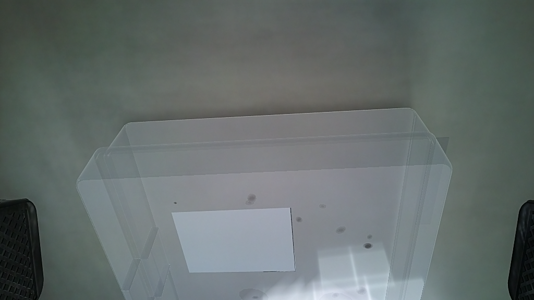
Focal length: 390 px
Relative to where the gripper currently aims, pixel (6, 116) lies 81 mm to the left and 19 mm up.
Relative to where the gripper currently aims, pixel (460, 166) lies 61 mm to the right and 2 mm up.
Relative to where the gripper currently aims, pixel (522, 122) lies 75 mm to the right and 18 mm up.
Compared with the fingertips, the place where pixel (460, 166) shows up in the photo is higher.
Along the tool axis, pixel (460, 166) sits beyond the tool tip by 49 mm.
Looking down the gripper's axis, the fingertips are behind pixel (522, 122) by 43 mm.
